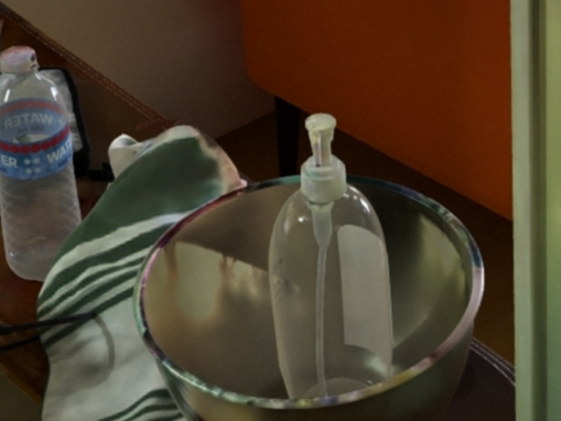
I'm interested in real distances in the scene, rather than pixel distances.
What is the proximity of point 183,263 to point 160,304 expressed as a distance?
0.04m

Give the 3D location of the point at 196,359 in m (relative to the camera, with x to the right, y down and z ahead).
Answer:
(-0.063, 0.112, 2.022)

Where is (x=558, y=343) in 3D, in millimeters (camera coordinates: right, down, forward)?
(185, 89, 1802)

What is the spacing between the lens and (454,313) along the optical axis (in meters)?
2.00

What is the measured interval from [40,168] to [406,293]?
31.2cm

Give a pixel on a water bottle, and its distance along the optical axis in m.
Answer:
(30, 120), 2.104 m

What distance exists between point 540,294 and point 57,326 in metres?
0.46

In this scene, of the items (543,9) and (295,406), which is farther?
(295,406)

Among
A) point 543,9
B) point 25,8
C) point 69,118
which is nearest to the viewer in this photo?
point 543,9

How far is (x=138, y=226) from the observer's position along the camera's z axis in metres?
2.09

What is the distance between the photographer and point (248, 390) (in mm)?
2042

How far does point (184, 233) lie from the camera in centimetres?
199.8

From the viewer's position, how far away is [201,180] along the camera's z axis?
2.12m

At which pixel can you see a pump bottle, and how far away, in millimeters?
(306, 279), 1897 millimeters

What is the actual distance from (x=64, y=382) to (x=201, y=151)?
0.22 meters

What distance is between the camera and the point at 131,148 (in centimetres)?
218.8

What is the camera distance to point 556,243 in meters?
1.76

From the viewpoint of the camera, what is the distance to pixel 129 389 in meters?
2.04

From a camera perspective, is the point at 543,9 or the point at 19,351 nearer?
the point at 543,9
